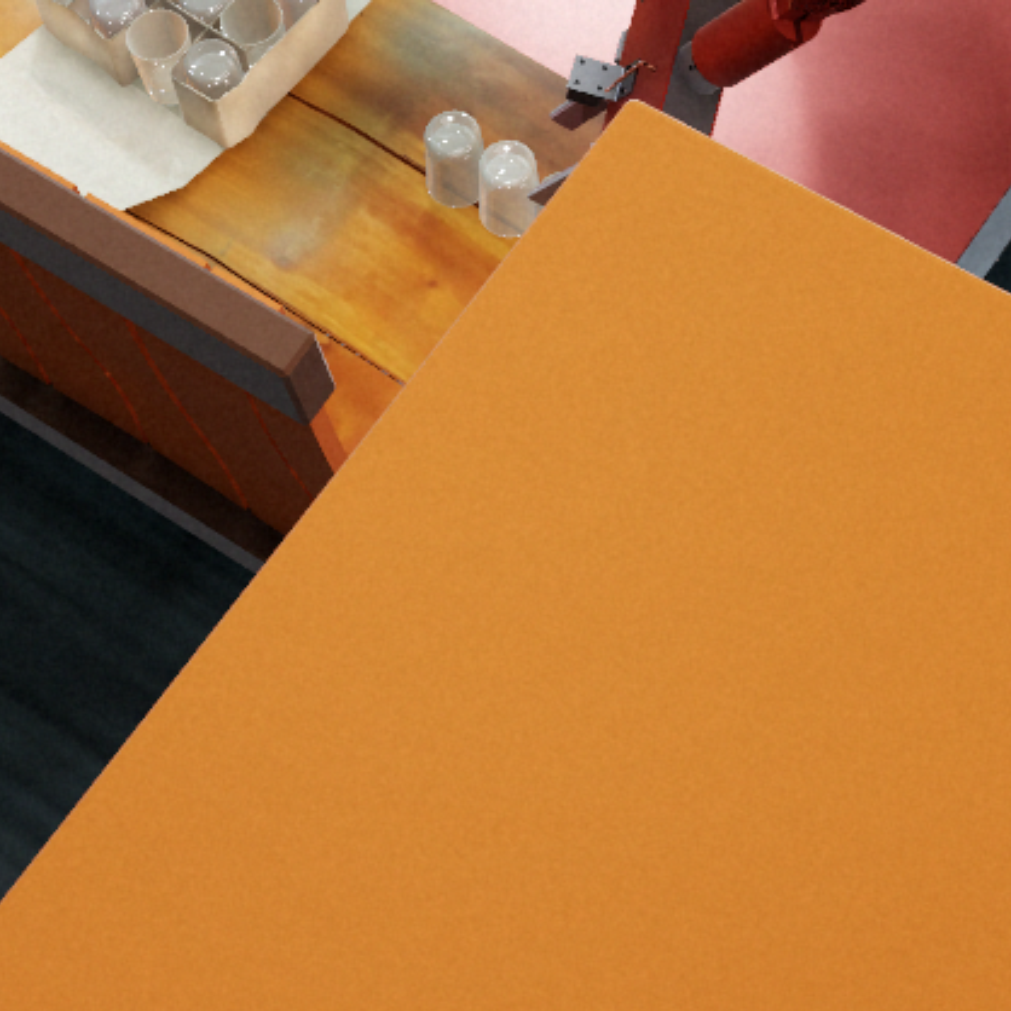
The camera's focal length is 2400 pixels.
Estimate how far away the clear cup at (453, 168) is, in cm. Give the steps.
True size ≈ 7.6 cm
Edges: (453, 111), (453, 207)
Size in pixels = 207 - 111 = 96 px
Distance = focal length * true size / size in pixels = 2400 * 7.6 / 96 = 190.0 cm
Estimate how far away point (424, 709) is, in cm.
93.8
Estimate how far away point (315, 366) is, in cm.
129.5
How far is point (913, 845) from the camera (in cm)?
89.5
